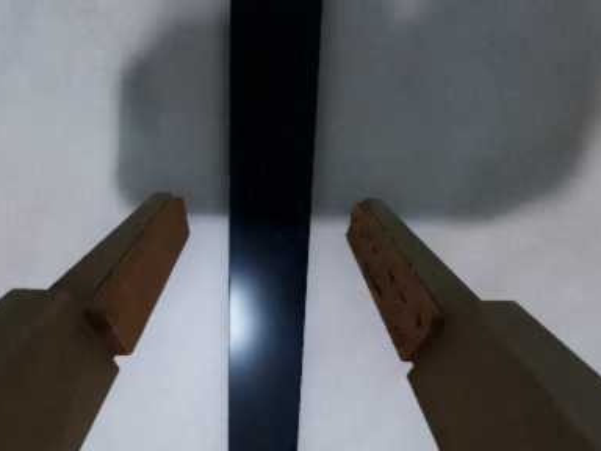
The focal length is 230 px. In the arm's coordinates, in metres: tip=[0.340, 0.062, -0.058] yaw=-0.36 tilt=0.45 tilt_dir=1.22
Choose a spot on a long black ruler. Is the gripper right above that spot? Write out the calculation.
Long black ruler: pixel (276, 281)
Where the gripper would land: (267, 211)
Offset right in the picture ≈ 0.004 m
Offset up in the picture ≈ -0.026 m
Picture right, in the arm's axes = (cos(yaw), sin(yaw)) = (cos(-0.36), sin(-0.36)) = (0.936, -0.352)
Picture up, in the arm's axes = (-sin(yaw), cos(yaw)) = (0.352, 0.936)
Move = offset right × picture right + offset up × picture up = 0.004 × (0.936, -0.352) + (-0.026) × (0.352, 0.936) = (-0.005, -0.026) m
Target = tip + move = (0.340, 0.062) + (-0.005, -0.026) = (0.335, 0.036) m
Length of the move = √((-0.005)² + (-0.026)²) = 0.026 m
Lined up (within 0.02 m)? 0.026 ≥ 0.02, so no
